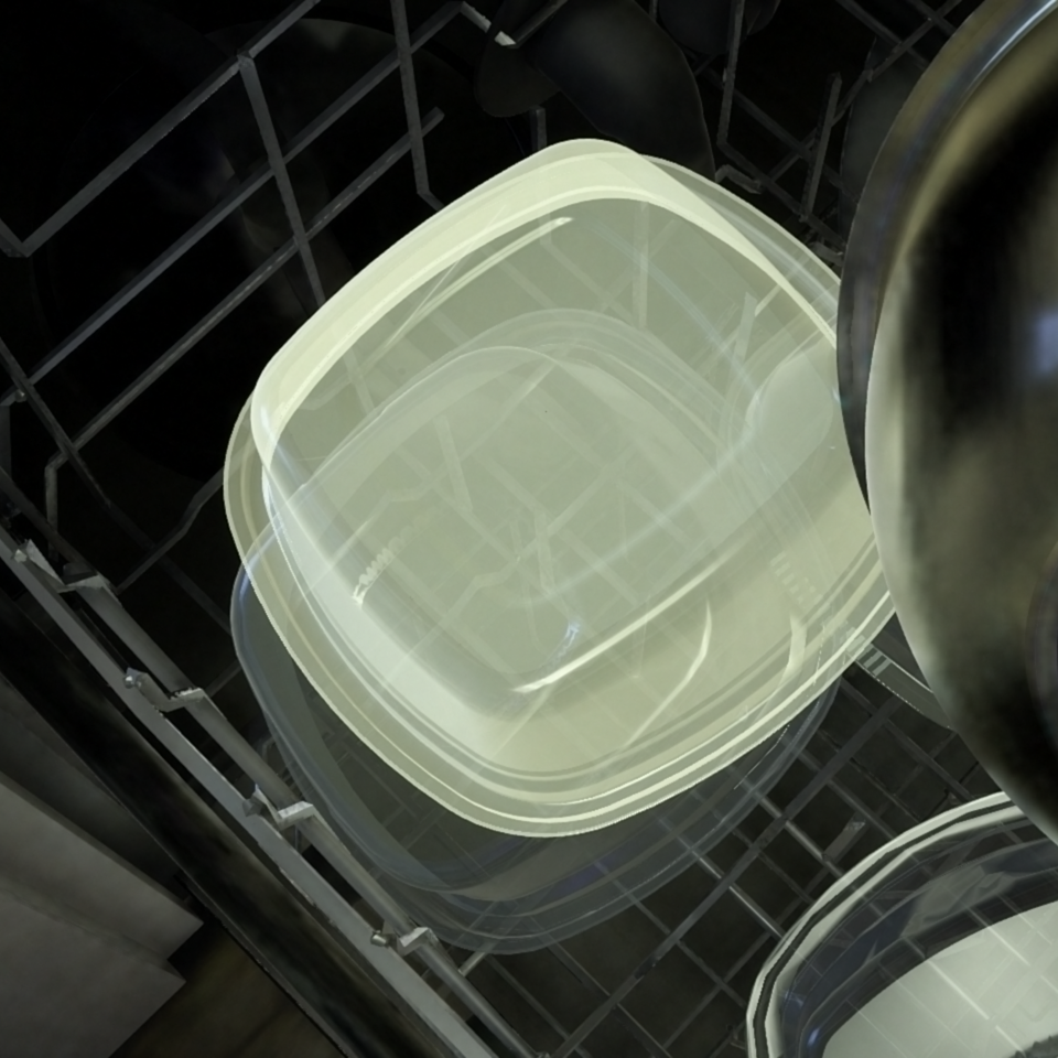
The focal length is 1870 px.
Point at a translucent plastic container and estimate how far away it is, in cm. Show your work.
Location: (355, 525)
Endpoints: (393, 245), (771, 734)
Size in the image = √((771 - 393)² + (734 - 245)²) = 618 px
Real size ≈ 16.5 cm
Depth = focal length × real size / size in the image = 1870 × 16.5 / 618 = 49.9 cm
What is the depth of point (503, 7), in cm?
58.4
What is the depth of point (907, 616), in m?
0.300
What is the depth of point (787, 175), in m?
1.113
